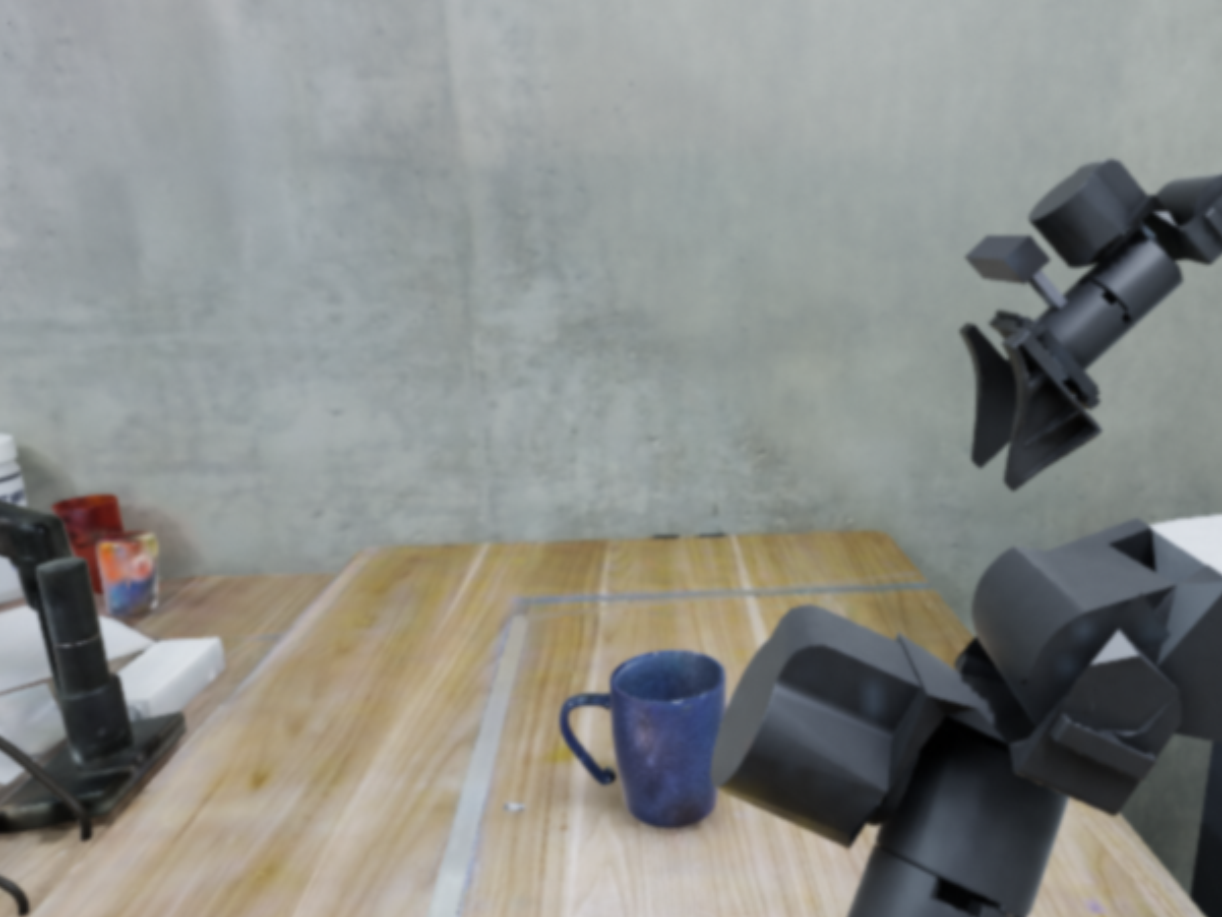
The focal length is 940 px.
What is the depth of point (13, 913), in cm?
65.9
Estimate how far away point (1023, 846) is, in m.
0.32
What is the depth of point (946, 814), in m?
0.32
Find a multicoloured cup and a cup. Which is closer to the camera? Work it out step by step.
Multicoloured cup: at (129, 596), depth ≈ 118.2 cm
Cup: at (684, 704), depth ≈ 63.1 cm
Compare the depths: 63.1 < 118.2
Closer to the camera: cup
